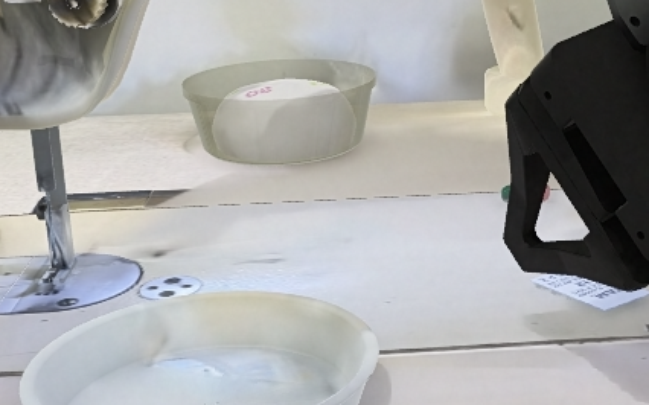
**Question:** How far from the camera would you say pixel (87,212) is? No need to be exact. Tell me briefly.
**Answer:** Pixel (87,212) sits about 0.60 meters away.

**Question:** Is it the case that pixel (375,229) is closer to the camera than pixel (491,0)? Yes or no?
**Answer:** Yes.

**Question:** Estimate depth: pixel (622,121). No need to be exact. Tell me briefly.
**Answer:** The camera is 0.31 meters from pixel (622,121).

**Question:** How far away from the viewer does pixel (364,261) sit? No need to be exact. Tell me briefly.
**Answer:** 0.52 meters, roughly.

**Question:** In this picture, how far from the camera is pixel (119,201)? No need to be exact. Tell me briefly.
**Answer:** Roughly 0.62 meters from the viewpoint.

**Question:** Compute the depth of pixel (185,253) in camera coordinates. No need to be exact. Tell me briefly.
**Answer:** About 0.54 meters from the camera.

